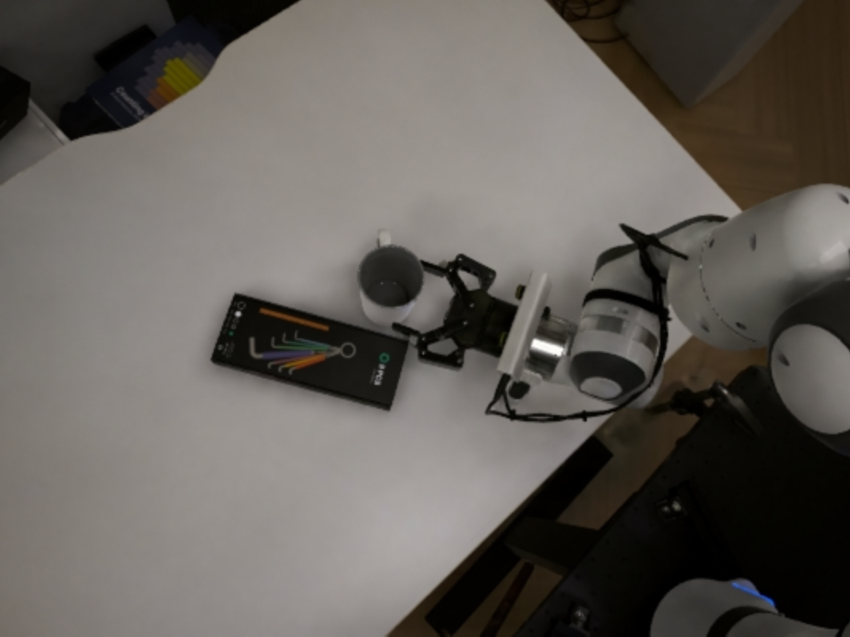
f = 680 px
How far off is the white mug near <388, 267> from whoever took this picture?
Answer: 932 mm
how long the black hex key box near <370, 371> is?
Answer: 244 mm
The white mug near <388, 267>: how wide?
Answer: 83 mm
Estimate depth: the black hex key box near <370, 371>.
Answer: 917 mm
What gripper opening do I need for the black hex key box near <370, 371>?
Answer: 99 mm
